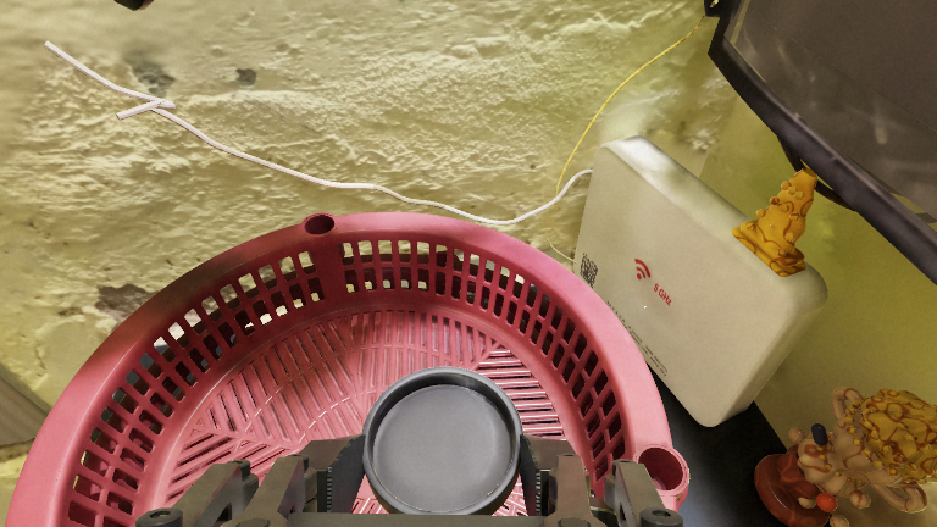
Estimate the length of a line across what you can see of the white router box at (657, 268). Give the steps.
Real size ≈ 20.6 cm
Opposite edges: (584, 211), (780, 364)
Size in the image = √((780 - 584)² + (364 - 211)²) = 249 px
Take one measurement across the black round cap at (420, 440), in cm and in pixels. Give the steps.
Real size ≈ 5.3 cm
Opposite edges: (365, 440), (519, 440)
Size in the image = 519 - 365 = 154 px
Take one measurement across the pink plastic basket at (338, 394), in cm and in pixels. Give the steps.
Real size ≈ 30.1 cm
Opposite edges: (75, 373), (642, 358)
Size in the image = √((642 - 75)² + (373 - 358)²) = 567 px
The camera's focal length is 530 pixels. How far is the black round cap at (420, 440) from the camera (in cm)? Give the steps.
Depth = focal length · real size / size in the image = 530 · 5.3 / 154 = 18.2 cm
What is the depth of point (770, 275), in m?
0.338
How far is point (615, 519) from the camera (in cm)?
12.2
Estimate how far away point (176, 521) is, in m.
0.080
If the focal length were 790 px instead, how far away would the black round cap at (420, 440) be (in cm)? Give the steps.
Depth = focal length · real size / size in the image = 790 · 5.3 / 154 = 27.2 cm
